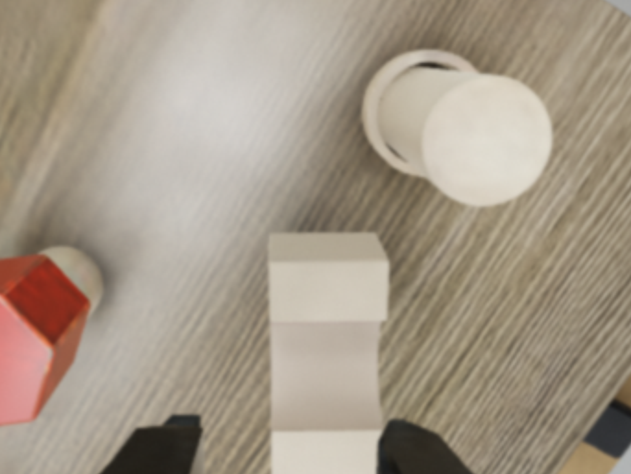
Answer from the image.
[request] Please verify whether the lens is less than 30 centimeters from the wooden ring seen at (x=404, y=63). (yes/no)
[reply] yes
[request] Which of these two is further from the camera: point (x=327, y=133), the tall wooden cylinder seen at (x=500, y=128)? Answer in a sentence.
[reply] I'd go with point (x=327, y=133).
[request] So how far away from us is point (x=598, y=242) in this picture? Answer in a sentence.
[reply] Its depth is about 26 centimeters.
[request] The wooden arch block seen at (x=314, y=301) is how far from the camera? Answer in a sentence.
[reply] I'd say 17 centimeters.
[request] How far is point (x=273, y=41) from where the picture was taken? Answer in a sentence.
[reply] Point (x=273, y=41) sits about 24 centimeters away.
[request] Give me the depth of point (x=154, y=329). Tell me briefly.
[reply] 26 centimeters.
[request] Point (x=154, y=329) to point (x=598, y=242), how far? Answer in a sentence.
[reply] It comes to 17 centimeters.
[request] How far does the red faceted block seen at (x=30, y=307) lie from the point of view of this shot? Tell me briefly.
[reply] 19 centimeters, roughly.
